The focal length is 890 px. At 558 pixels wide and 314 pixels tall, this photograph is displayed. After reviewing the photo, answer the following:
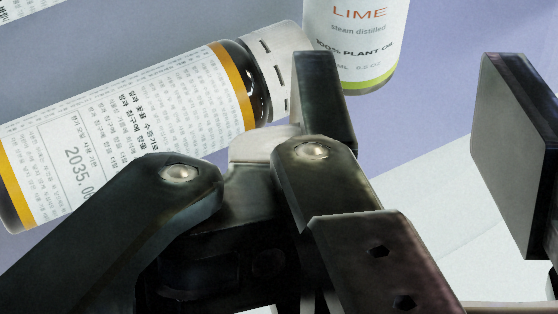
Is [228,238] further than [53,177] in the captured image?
No

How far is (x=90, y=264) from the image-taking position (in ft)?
0.328

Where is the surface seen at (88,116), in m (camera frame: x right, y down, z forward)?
(-0.041, -0.009, 0.189)

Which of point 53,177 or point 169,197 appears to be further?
point 53,177

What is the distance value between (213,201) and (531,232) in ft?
0.178

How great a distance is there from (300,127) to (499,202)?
3.9 centimetres

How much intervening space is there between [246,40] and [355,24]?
0.026 meters

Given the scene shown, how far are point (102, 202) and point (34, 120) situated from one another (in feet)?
0.279

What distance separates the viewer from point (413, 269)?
3.71 inches

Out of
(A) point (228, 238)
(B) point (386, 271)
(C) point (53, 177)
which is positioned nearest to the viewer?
(B) point (386, 271)

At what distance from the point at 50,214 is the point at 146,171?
0.263ft

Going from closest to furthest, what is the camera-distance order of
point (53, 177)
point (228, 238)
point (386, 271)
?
point (386, 271) < point (228, 238) < point (53, 177)

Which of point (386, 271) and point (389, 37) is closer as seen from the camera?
point (386, 271)

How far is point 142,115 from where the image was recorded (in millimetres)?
191

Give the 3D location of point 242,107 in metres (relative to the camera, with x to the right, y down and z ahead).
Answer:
(-0.008, -0.011, 0.197)

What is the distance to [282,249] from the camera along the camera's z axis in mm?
123

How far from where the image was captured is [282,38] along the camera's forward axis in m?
0.202

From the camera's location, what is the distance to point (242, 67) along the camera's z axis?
0.647 ft

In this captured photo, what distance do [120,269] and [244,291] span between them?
2.8 cm

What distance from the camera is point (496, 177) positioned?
15.9 cm

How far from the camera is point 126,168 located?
0.119 meters

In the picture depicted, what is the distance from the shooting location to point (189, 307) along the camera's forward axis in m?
0.122

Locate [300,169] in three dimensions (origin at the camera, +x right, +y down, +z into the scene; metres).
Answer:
(0.003, 0.002, 0.120)
